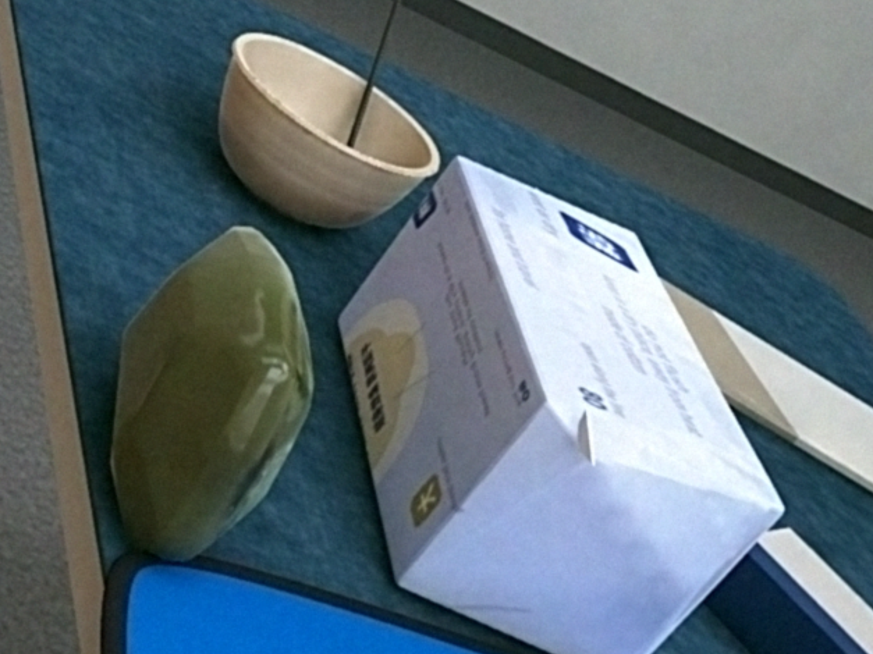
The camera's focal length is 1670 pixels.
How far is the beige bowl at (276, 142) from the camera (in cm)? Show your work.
Physical size ≈ 10.7 cm
Edges: (224, 85), (402, 197)
Size in pixels = sqrt((402 - 224)^2 + (197 - 85)^2) = 210 px
Depth = focal length * physical size / size in pixels = 1670 * 10.7 / 210 = 85.1 cm
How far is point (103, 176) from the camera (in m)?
0.796
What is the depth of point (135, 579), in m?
0.550
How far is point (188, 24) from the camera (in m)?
1.037
